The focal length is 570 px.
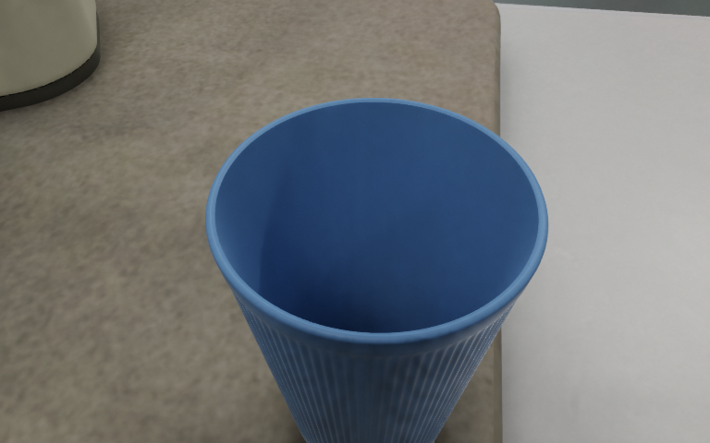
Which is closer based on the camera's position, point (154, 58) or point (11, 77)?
point (11, 77)

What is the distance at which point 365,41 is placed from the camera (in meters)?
0.40

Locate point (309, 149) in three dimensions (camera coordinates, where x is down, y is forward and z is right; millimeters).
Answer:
(-21, 168, -13)

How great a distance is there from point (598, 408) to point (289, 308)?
0.533 feet

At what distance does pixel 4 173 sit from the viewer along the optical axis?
31.0cm

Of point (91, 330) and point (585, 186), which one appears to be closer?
point (91, 330)

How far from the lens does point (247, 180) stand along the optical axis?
15.4cm

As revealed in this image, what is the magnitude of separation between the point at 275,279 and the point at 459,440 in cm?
9.3

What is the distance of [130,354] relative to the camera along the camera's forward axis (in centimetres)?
23.4

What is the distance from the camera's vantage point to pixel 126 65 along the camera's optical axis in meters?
0.38

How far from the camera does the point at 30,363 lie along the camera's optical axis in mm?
232

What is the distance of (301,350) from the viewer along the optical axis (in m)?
0.12

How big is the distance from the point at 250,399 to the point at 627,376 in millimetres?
181

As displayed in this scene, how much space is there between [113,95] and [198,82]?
0.05 meters

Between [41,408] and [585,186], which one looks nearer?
[41,408]

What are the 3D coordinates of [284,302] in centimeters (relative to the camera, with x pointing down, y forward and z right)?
(2.7, 19.1, -2.4)

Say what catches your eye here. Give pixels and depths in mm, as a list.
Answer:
- blue cup [416, 224]: 189 mm

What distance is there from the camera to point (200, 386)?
0.23 metres
